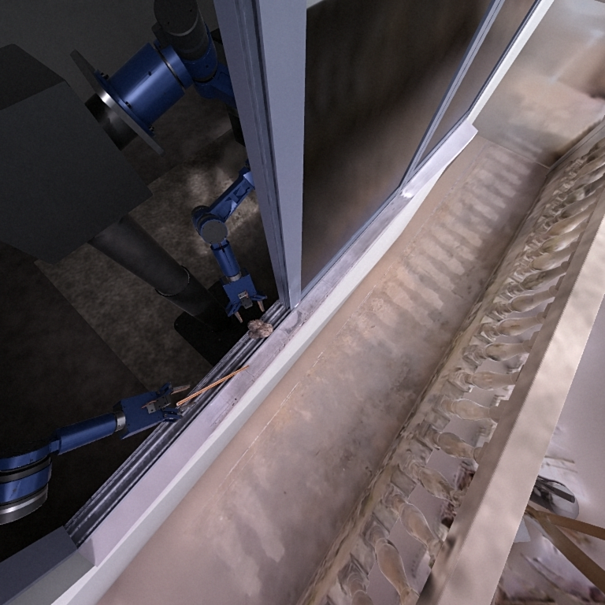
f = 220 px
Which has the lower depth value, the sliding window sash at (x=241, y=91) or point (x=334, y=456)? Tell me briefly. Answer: I'd say the sliding window sash at (x=241, y=91).
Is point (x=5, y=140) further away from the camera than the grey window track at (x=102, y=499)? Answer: No
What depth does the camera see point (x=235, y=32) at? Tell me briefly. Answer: It's 190 millimetres away.
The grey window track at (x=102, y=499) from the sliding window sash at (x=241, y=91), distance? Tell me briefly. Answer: That's roughly 1037 millimetres.
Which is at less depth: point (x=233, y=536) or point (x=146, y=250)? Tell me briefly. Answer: Point (x=146, y=250), I think.
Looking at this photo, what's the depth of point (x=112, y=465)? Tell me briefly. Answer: 1533 millimetres.
